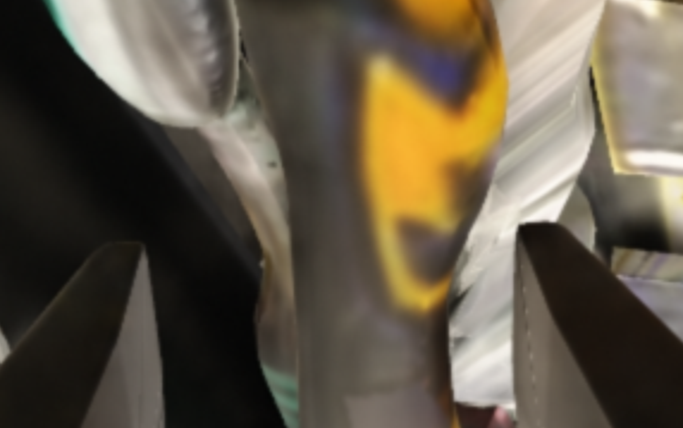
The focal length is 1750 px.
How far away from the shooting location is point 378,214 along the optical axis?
0.349 ft

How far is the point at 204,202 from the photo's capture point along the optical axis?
163 mm

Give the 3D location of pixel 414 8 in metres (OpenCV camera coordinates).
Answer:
(0.004, -0.011, 0.096)

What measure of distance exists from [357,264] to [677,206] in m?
0.044

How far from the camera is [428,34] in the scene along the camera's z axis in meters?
0.097

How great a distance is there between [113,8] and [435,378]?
3.3 centimetres

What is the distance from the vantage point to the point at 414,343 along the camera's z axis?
0.115 m

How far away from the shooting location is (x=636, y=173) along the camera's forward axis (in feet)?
0.448

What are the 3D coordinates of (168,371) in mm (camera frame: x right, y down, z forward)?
(-16, 14, 162)

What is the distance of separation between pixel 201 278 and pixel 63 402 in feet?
0.247

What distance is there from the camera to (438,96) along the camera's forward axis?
100 mm

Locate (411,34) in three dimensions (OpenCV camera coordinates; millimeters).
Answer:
(4, -10, 97)

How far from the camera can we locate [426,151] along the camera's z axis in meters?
0.102

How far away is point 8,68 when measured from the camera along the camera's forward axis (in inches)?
5.71

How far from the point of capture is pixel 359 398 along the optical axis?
11.8cm
